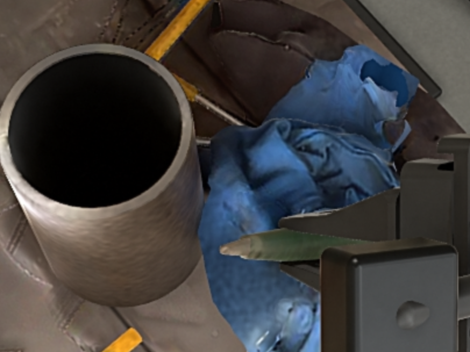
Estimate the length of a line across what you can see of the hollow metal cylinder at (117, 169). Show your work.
Actual size ≈ 9.4 cm
Edges: (24, 214), (195, 133)
Apparent size = √((195 − 24)² + (214 − 133)²) = 189 px
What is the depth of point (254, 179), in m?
0.77
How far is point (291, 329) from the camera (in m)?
0.73
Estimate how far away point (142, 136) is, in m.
0.78
